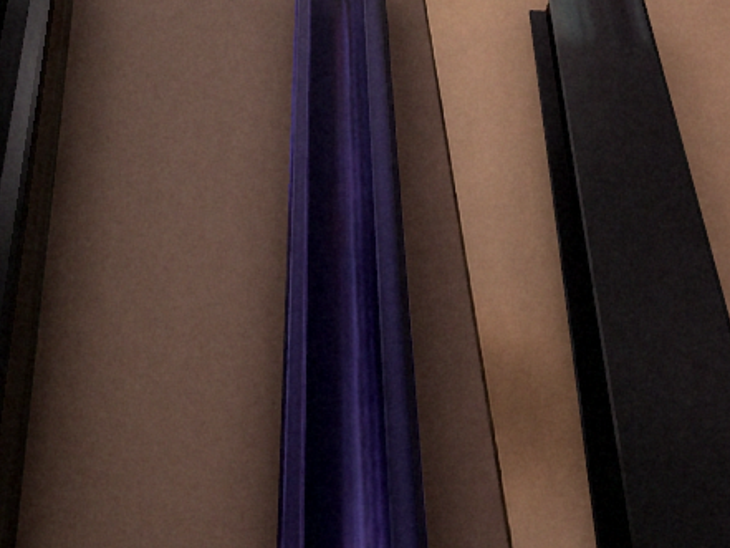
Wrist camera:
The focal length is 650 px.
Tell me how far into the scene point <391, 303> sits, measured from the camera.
19.0 centimeters.
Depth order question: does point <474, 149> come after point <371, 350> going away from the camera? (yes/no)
Yes.
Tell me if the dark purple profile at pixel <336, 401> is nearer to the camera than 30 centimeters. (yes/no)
Yes.
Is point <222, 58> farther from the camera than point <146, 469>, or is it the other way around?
Point <222, 58>.
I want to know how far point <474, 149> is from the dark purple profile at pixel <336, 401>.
11.5 centimeters.
